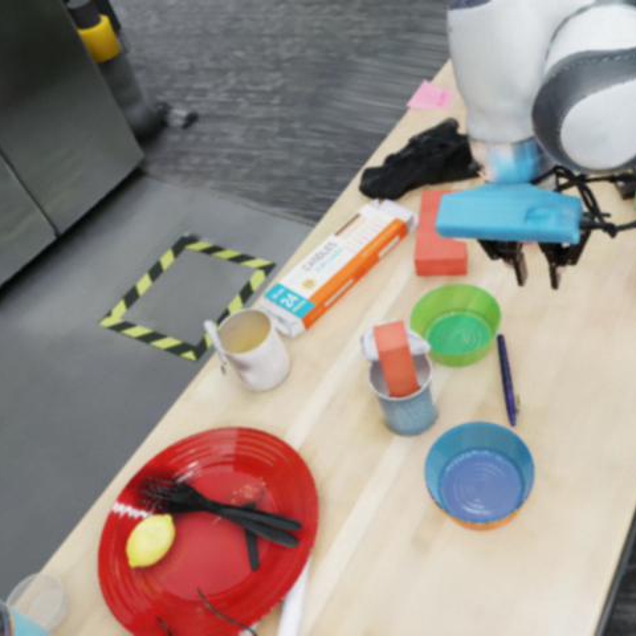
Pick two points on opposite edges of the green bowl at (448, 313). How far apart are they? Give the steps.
Real size: about 11.8 cm
Edges: (410, 325), (499, 325)
Size in pixels = 499 - 410 = 89 px
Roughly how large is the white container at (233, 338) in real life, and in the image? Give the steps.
Real size: about 11.2 cm
Edges: (235, 312), (266, 390)
Size in pixels = sqrt((266 - 235)^2 + (390 - 312)^2) = 84 px
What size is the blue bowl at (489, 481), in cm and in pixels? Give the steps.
Real size: about 11.6 cm
Edges: (441, 434), (516, 509)
Size in pixels = sqrt((516 - 441)^2 + (509 - 434)^2) = 106 px
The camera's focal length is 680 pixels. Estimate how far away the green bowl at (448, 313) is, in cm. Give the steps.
Depth = focal length * real size / size in pixels = 680 * 11.8 / 89 = 90.2 cm
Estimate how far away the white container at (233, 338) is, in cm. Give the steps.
Depth = focal length * real size / size in pixels = 680 * 11.2 / 84 = 90.7 cm
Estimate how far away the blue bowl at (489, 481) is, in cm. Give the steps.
Depth = focal length * real size / size in pixels = 680 * 11.6 / 106 = 74.4 cm
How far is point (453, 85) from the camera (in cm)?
132.6
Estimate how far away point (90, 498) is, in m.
2.04
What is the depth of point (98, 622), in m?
0.76
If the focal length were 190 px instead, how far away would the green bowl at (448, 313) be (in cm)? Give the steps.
Depth = focal length * real size / size in pixels = 190 * 11.8 / 89 = 25.2 cm
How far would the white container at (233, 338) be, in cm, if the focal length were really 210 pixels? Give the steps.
Depth = focal length * real size / size in pixels = 210 * 11.2 / 84 = 28.0 cm
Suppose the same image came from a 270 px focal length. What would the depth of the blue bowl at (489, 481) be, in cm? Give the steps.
Depth = focal length * real size / size in pixels = 270 * 11.6 / 106 = 29.5 cm
